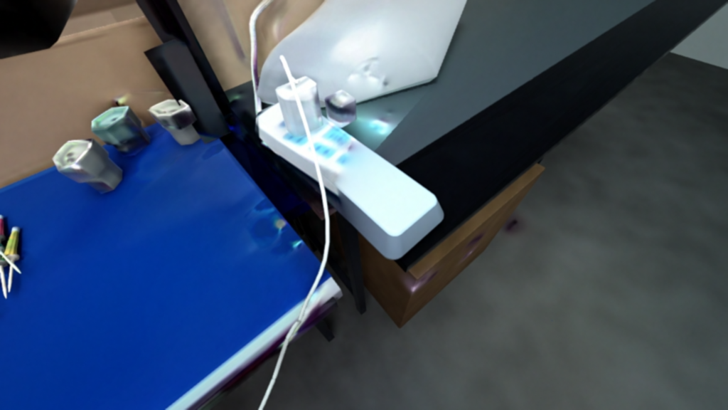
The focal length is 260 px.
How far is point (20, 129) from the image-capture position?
336 millimetres

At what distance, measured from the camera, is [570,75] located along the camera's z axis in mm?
467

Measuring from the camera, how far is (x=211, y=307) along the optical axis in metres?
0.25

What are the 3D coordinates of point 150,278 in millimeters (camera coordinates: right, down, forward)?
(-220, 76, 273)

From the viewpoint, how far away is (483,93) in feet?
1.46

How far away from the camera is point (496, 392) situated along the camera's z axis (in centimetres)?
80.7

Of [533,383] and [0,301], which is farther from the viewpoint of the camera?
[533,383]

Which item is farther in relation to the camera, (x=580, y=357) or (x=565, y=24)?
(x=580, y=357)

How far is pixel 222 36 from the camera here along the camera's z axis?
0.43 m

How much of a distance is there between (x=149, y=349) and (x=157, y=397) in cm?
4.1

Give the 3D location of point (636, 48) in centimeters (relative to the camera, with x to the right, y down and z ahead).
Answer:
(53.0, -30.5, 51.5)

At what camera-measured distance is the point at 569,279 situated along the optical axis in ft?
3.28

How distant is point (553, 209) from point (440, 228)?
46.05 inches

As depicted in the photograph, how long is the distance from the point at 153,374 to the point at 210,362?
4.7 cm

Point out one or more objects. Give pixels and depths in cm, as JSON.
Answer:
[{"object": "silvery hexagonal block", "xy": [82, 154], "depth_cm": 30.7}, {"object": "white power strip", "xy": [386, 223], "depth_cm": 25.9}, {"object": "white cable", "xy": [281, 58], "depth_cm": 25.8}]

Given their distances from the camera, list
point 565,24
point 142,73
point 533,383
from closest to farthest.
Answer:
1. point 142,73
2. point 565,24
3. point 533,383

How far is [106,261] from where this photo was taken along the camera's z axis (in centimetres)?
28.6

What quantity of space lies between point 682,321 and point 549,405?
58.3cm
